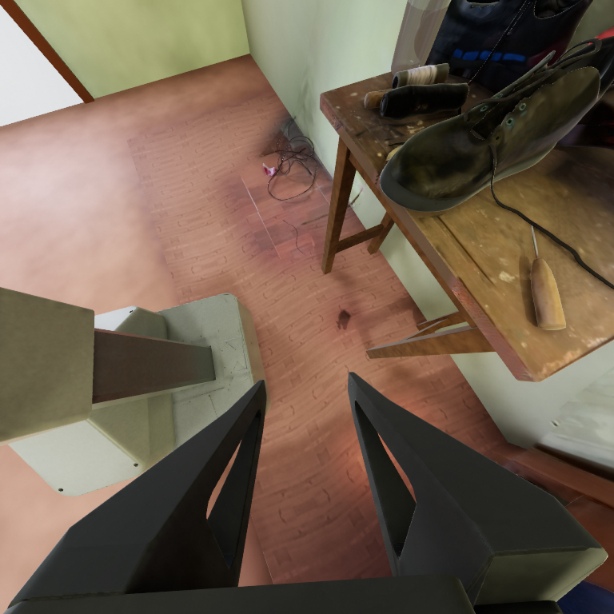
Less than 630 millimeters between the lens and the black shoelace near (560, 241)?
Yes.
Please compute the straight-line distance between the black shoelace near (560, 241) and the awl near (546, 306). Give it in mm. Just the number.
116
Depth reading at the awl near (546, 306) (mm)? Just the number.
222
please estimate depth for the point at (471, 472)
Give it in mm. Just the number.
40
Tell me how far it is between the black cylinder near (423, 103) and the point at (471, 472). Give it in mm. Just the number.
495
